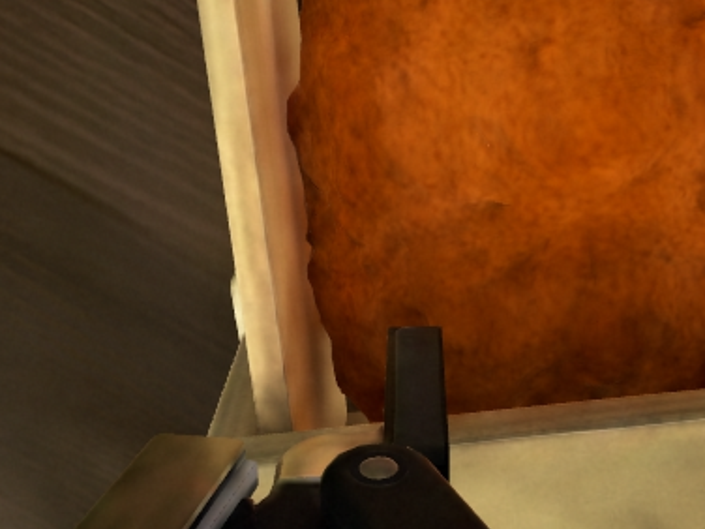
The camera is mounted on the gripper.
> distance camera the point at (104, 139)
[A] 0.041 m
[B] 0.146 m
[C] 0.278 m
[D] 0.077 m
[C] 0.278 m
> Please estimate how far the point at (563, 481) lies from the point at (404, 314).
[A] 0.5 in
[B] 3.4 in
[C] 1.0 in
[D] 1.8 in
[D] 1.8 in
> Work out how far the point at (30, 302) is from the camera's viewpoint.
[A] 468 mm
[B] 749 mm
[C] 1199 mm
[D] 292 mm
[D] 292 mm
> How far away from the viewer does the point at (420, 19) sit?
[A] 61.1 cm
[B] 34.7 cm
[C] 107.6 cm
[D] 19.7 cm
[D] 19.7 cm
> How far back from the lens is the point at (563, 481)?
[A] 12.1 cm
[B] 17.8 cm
[B] 17.8 cm
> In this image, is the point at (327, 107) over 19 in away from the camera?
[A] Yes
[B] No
[B] No
